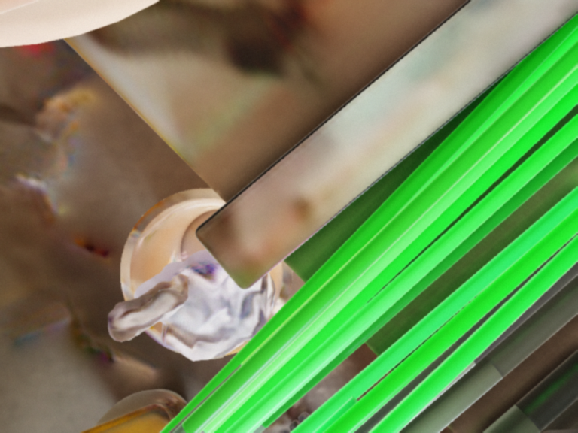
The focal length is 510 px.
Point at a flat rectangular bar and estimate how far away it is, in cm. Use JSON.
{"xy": [388, 111], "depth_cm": 16.8}
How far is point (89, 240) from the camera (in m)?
0.997
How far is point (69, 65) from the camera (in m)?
0.973
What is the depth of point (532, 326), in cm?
18.6
